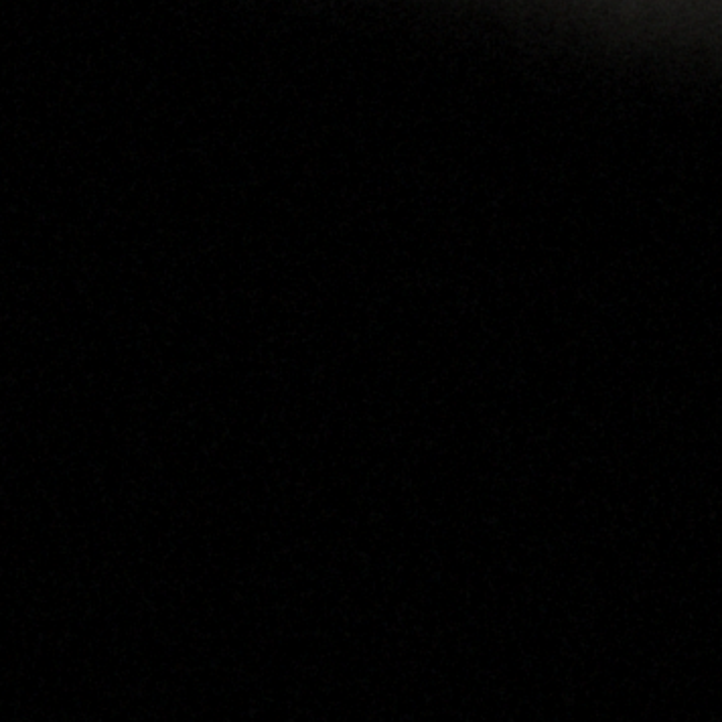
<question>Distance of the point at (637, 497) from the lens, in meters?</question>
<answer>1.90</answer>
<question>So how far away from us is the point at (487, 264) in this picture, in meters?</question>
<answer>1.65</answer>
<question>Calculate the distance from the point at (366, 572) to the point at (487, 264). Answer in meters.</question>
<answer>0.45</answer>
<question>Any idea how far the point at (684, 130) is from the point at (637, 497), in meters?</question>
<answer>0.53</answer>
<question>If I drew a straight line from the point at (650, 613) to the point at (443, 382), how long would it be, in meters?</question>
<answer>0.59</answer>
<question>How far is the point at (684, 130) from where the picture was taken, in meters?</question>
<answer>1.68</answer>
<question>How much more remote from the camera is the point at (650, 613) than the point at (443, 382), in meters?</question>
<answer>0.31</answer>
